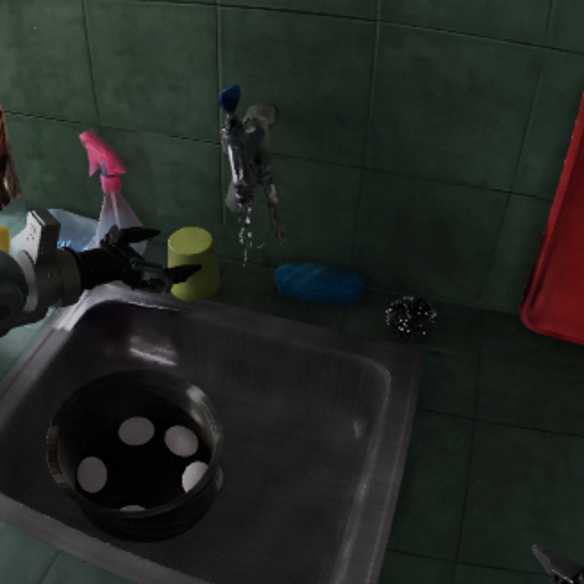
Query: Camera distance of the grey rag @ 254,113?
Result: 27.6 in
Query: How far is it from the grey rag @ 254,113 over to the surface at 574,186?
Result: 16.7 in
Query: Guess how far the surface at 86,258 is from the lens.
Result: 27.8 in
Query: Distance of the surface at 147,470 from the lens?
Result: 31.9 in
Query: what depth is the surface at 100,447 at
Result: 32.7 in
Query: Find the distance between the surface at 574,186 and the camera.
Result: 27.0 in
